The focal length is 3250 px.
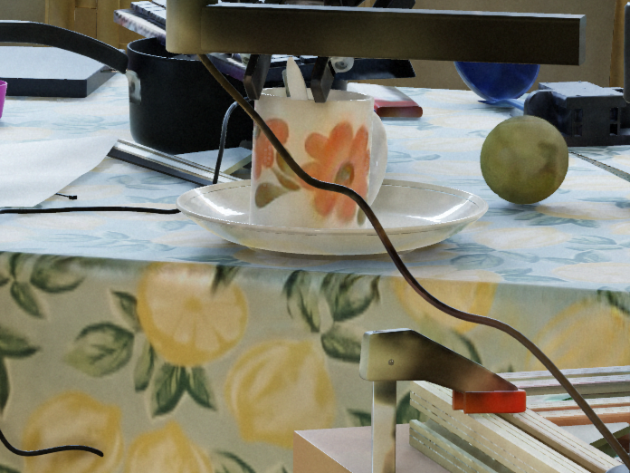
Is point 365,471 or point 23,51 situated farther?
point 23,51

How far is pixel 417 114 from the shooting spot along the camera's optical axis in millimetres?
2877

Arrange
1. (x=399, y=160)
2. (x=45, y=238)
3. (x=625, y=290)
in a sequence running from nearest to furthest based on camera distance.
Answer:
(x=625, y=290), (x=45, y=238), (x=399, y=160)

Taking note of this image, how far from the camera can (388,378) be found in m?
1.71

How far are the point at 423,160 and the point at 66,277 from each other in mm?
501

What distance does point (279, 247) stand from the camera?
2204mm

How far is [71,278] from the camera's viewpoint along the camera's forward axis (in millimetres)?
2233

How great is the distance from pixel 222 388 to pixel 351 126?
0.20m

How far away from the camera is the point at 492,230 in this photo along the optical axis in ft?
7.70

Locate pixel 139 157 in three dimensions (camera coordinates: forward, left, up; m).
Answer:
(2.606, 0.141, 0.064)

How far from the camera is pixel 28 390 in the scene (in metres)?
2.26

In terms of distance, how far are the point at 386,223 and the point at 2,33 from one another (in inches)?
17.04

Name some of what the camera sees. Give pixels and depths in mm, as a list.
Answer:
- white plate [338, 244]: 2185 mm
- green fruit [525, 167]: 2417 mm

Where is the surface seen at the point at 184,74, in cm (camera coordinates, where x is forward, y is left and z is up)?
(262.3, 10.6, 13.0)

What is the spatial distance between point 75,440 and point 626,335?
1.303 ft

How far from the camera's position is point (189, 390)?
2.22 m

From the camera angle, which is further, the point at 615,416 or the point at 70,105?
the point at 70,105

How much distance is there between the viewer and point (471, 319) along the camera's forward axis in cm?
165.8
